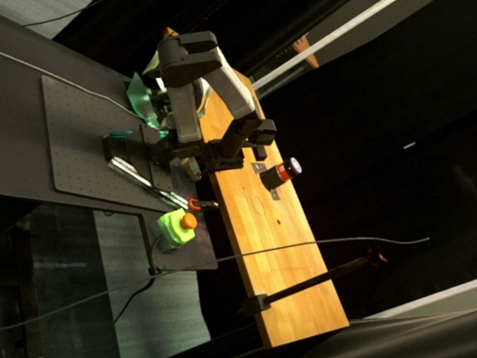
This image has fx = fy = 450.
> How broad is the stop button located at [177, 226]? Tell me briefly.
To fit around the stop button located at [177, 226], the fingers should spread 91 mm.
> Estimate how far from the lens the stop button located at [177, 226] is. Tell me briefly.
The stop button located at [177, 226] is at a depth of 1080 mm.
